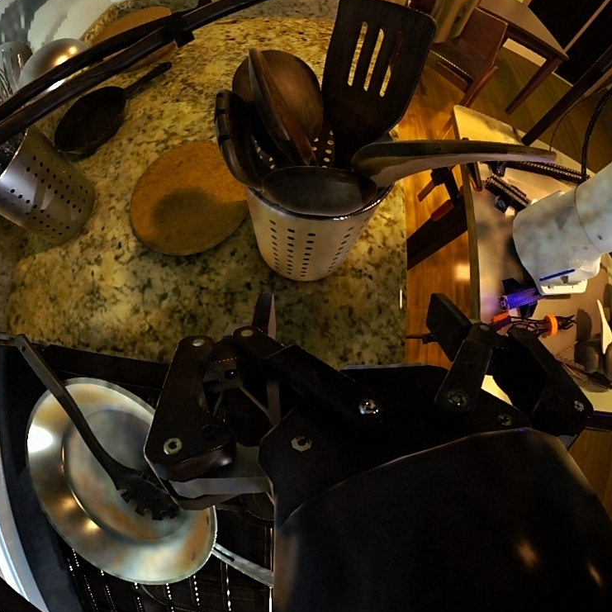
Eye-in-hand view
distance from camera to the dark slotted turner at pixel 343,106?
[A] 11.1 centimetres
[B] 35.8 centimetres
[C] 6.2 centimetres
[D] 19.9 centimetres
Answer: [D]
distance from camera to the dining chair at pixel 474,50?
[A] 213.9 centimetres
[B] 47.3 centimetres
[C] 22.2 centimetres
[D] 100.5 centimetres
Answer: [D]
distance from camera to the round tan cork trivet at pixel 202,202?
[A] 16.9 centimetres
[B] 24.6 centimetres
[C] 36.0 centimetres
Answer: [C]
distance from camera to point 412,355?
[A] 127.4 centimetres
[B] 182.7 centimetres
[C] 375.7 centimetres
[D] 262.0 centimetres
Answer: [A]
